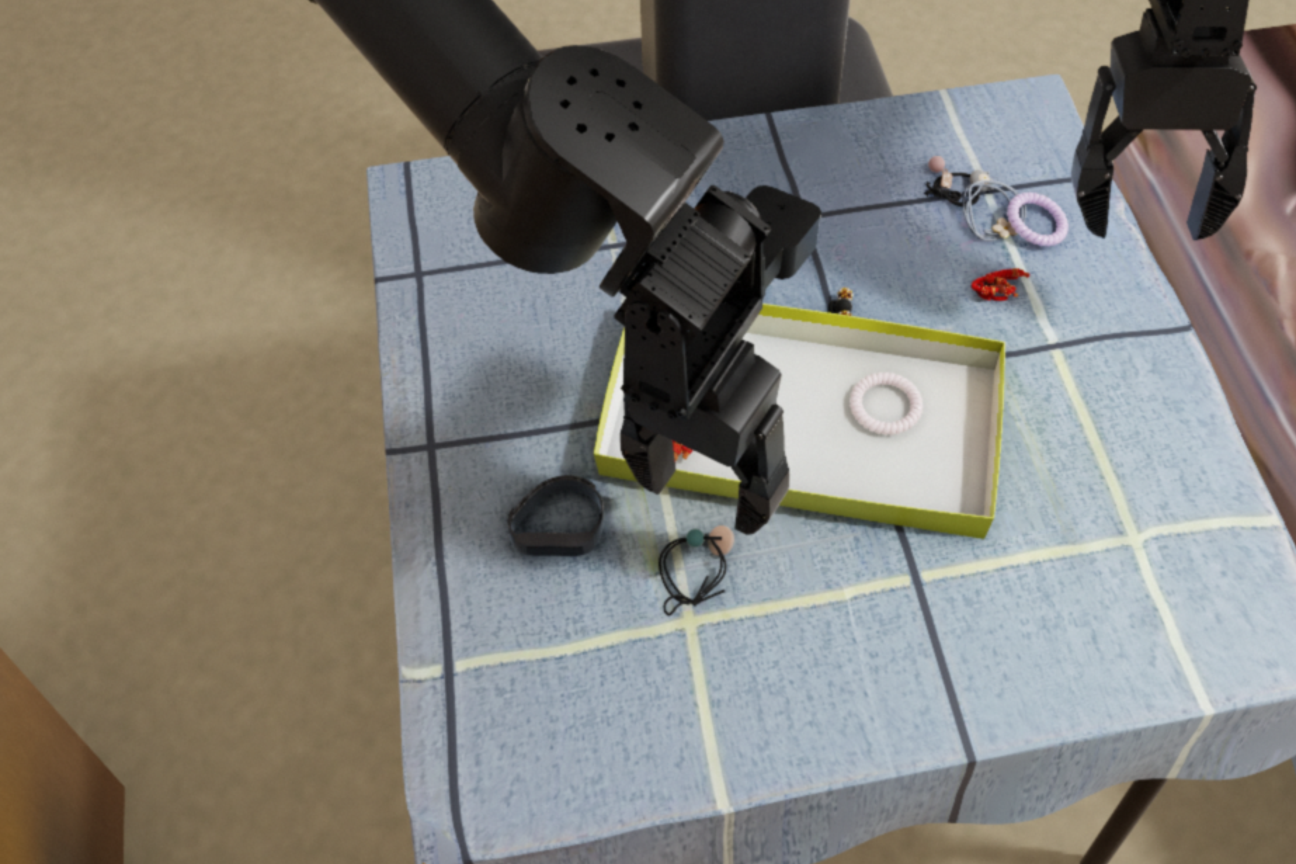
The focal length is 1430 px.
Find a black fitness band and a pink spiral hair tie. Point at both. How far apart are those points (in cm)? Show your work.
Black fitness band: pixel (574, 542), depth ≈ 99.2 cm
Pink spiral hair tie: pixel (855, 405), depth ≈ 107.4 cm
Offset across the image ≈ 22.2 cm
Depth offset = 107.4 - 99.2 = 8.2 cm
Distance = √(offset across the image² + depth offset²) = √(22.2² + 8.2²) = 23.7 cm
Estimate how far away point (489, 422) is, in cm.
107.4
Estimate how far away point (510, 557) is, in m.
1.00
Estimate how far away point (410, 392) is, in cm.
109.0
